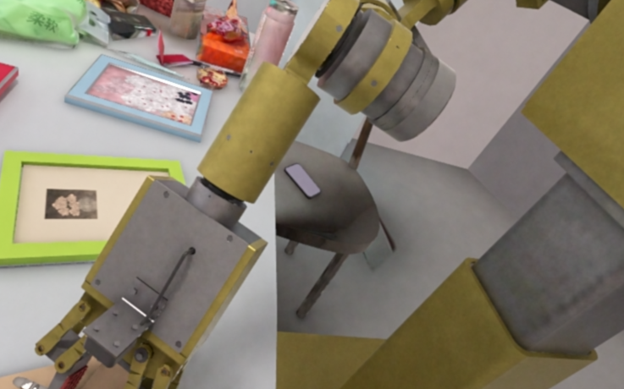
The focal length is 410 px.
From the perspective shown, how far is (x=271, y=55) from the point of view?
81.9 cm

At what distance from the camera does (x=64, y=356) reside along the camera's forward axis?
0.28 meters

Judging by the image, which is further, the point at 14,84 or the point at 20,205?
the point at 14,84

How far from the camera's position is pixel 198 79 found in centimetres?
83.4

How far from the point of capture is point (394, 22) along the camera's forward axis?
0.898 ft

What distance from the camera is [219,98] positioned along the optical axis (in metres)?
0.82

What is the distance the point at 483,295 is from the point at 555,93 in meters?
0.26

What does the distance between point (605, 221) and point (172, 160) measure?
0.55 metres

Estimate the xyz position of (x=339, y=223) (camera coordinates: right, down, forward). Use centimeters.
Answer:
(7.2, 7.8, 113.7)

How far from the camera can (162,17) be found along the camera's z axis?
999mm

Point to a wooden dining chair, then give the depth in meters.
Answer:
[328, 229], 1.099 meters

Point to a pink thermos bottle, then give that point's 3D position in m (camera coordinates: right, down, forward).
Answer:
[273, 35], at (-0.077, -0.313, 0.791)

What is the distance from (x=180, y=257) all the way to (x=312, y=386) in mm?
783

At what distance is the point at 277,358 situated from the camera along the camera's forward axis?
0.95m

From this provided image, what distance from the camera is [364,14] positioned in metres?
0.28

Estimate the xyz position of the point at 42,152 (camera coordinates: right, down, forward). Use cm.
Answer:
(-36.2, -5.6, 52.6)

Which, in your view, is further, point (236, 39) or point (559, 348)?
point (236, 39)

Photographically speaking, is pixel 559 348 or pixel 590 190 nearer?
pixel 590 190

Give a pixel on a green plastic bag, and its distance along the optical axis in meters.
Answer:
[63,7], 0.719 meters

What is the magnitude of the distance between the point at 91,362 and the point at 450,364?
0.45 meters
